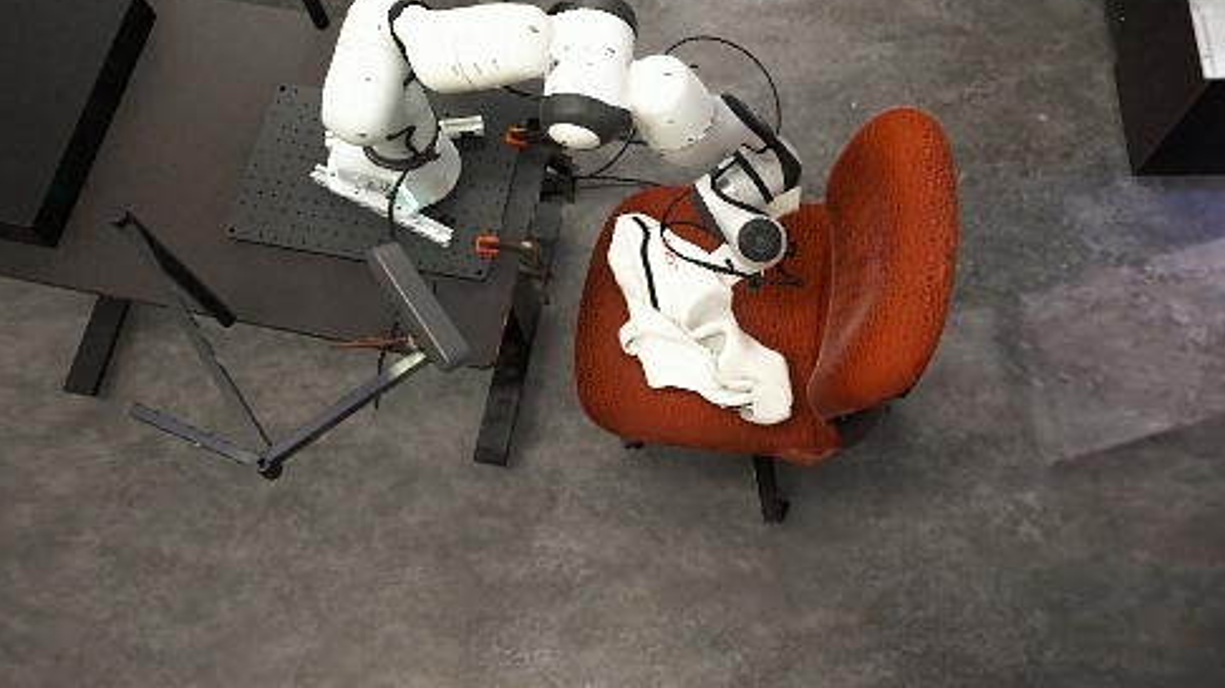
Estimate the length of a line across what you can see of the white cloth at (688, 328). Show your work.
Real span ≈ 20.9 cm
Edge pixels: (643, 364), (733, 294)
Span in pixels = √((733 - 643)² + (364 - 294)²) = 114 px
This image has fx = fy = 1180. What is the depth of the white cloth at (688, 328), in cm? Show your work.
Distance from the camera = focal length · real span / span in pixels = 1180 · 20.9 / 114 = 216.3 cm
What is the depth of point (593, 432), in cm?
261.0
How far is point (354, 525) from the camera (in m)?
2.552
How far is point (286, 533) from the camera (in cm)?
255.2
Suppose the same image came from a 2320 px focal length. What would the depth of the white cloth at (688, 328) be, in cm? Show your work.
Distance from the camera = focal length · real span / span in pixels = 2320 · 20.9 / 114 = 425.3 cm
